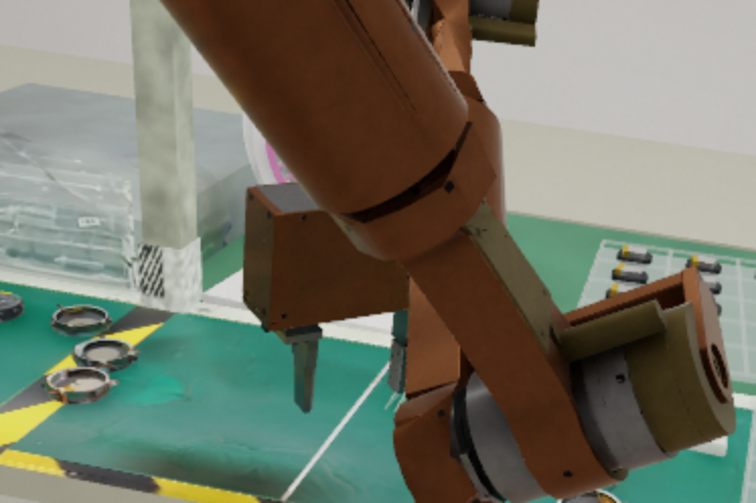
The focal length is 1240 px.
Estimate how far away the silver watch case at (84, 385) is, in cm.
95.2
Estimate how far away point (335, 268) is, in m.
0.806
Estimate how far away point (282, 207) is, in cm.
76.9
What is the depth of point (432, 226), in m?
0.438
